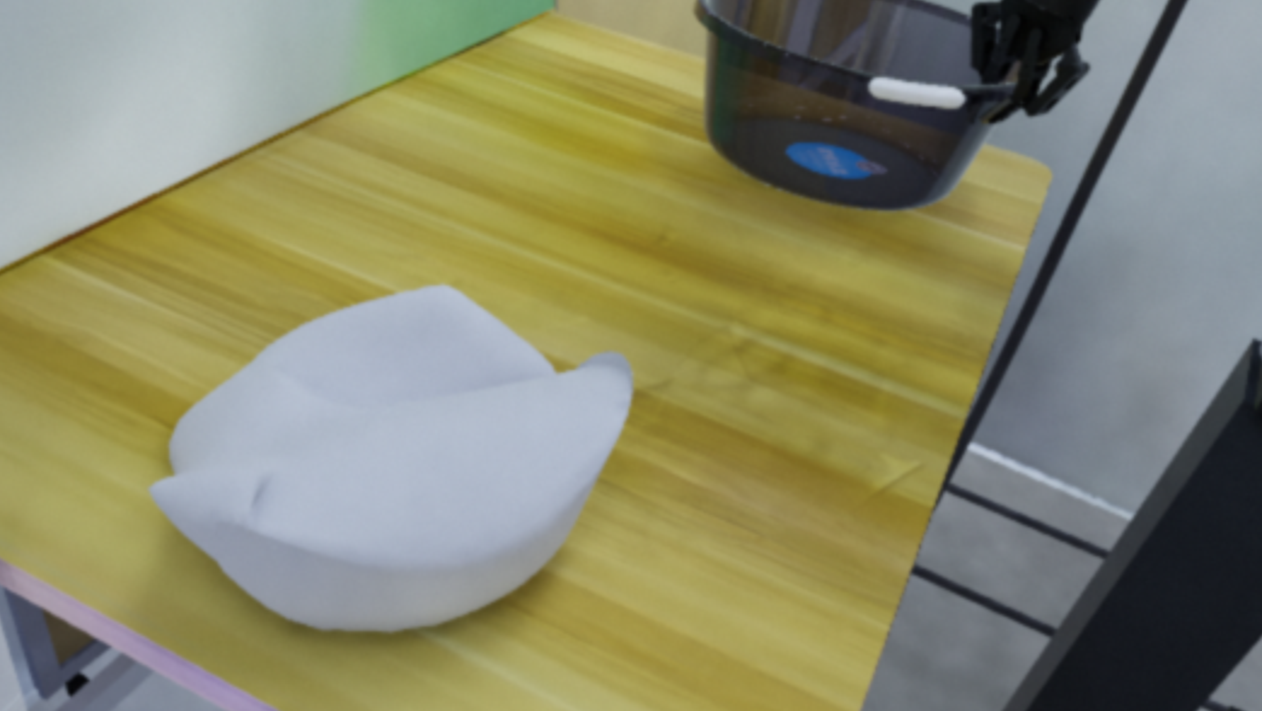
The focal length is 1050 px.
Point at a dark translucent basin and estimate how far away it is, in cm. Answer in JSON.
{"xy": [910, 93], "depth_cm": 97.1}
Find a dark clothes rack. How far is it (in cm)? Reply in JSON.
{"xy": [1093, 168], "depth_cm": 128.8}
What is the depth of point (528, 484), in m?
0.583
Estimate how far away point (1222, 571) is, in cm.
104.8
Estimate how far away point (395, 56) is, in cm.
122.7
